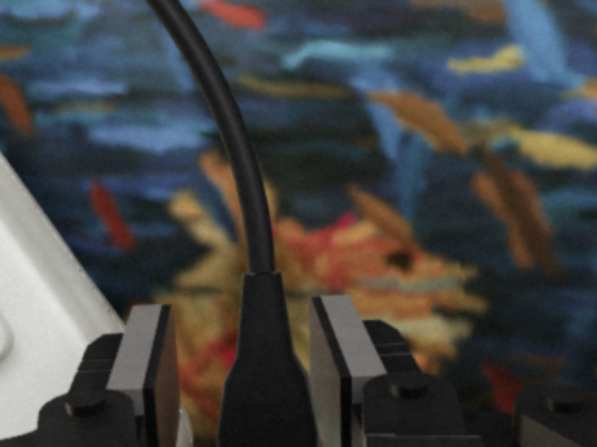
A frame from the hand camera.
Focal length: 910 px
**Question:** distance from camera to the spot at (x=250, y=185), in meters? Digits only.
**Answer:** 0.187

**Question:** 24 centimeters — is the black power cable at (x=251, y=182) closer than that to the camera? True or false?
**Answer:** true

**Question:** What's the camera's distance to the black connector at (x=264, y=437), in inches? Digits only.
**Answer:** 7.2

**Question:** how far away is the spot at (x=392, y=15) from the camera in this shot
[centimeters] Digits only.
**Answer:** 19.2

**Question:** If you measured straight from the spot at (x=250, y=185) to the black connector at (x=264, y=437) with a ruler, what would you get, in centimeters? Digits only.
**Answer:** 5.2

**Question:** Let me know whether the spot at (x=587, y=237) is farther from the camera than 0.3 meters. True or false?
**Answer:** false

